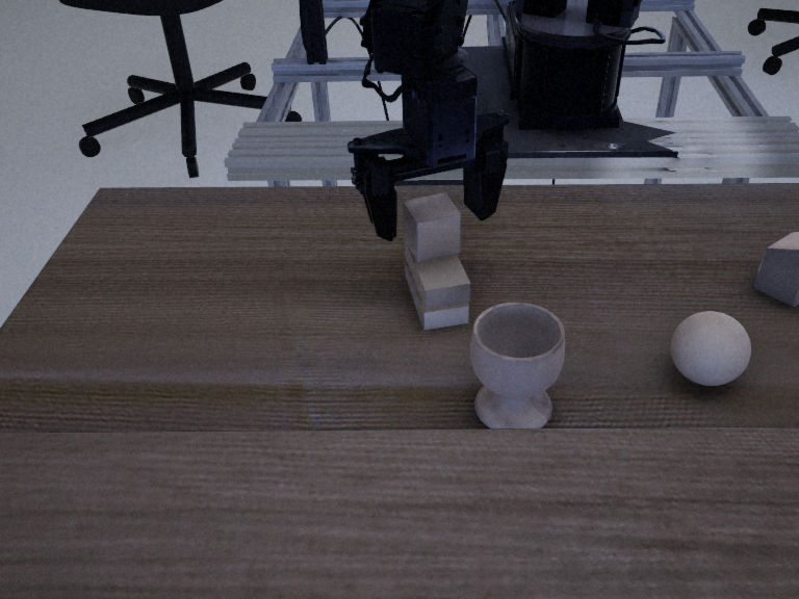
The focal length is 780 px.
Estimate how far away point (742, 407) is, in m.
0.434
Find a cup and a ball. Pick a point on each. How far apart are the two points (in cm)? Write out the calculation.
Cup: at (512, 345), depth ≈ 43.1 cm
Ball: at (706, 350), depth ≈ 42.3 cm
Difference in the image plane ≈ 10.4 cm
Depth difference = 43.1 − 42.3 = 0.8 cm
Straight-line distance = √(difference in the image plane² + depth difference²) = √(10.4² + 0.8²) = 10.4 cm
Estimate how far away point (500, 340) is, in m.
0.430
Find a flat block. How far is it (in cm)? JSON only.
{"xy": [453, 317], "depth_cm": 49.3}
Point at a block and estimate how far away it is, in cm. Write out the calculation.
Location: (430, 236)
Edge pixels: (426, 196), (438, 257)
Size in pixels = √((438 − 426)² + (257 − 196)²) = 62 px
Physical size ≈ 4.1 cm
Distance from the camera = focal length × physical size / size in pixels = 780 × 4.1 / 62 = 51.6 cm
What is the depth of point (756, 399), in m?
0.438
